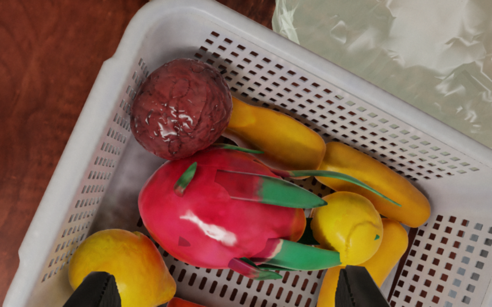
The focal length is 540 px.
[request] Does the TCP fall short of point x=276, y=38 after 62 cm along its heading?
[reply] nope
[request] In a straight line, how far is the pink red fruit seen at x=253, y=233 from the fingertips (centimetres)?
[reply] 26.8 cm
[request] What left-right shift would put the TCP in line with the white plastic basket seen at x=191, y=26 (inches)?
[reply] 1.3 in left
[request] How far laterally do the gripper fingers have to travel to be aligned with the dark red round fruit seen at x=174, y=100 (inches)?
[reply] 1.8 in left
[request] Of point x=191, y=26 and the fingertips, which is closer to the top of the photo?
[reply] point x=191, y=26
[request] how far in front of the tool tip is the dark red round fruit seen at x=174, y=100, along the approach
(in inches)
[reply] 9.1 in
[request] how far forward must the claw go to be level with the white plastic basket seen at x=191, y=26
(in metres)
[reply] 0.272 m
